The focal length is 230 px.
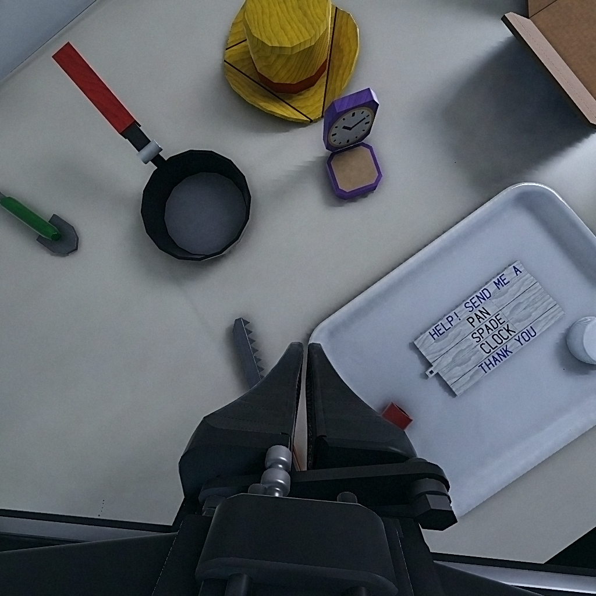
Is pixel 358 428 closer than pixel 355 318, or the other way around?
pixel 358 428

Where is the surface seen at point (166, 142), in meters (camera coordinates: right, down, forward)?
(-0.135, -0.160, 0.238)

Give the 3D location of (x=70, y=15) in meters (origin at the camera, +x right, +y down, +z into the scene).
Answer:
(-0.245, -0.303, 0.248)

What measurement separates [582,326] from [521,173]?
14.3cm

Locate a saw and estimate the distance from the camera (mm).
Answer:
(249, 359), 213 mm

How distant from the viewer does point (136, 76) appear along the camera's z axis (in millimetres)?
243

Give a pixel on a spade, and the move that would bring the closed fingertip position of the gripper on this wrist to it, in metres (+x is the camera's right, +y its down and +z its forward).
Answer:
(58, 237), offset (-0.248, -0.094, 0.113)

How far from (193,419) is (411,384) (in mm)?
207

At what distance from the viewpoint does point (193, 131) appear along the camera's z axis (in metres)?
0.236

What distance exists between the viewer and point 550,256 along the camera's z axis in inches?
8.07

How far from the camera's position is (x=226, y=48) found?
234 millimetres

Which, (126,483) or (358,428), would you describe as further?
(126,483)

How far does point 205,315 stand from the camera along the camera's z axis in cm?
22.7

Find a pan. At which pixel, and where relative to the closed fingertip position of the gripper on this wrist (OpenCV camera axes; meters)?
[191, 198], offset (-0.109, -0.131, 0.107)

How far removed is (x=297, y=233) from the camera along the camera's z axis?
0.737 ft

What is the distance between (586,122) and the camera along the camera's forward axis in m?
0.169

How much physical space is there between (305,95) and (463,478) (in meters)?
0.382

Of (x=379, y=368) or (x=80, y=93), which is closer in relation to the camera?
(x=379, y=368)

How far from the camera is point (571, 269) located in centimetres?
20.3

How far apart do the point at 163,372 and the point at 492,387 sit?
30.5 centimetres

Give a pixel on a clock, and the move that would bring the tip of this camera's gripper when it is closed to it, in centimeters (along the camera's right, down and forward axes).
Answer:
(343, 114), offset (3.1, -17.2, 5.3)

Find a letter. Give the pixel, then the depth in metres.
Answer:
(457, 341), 0.203 metres
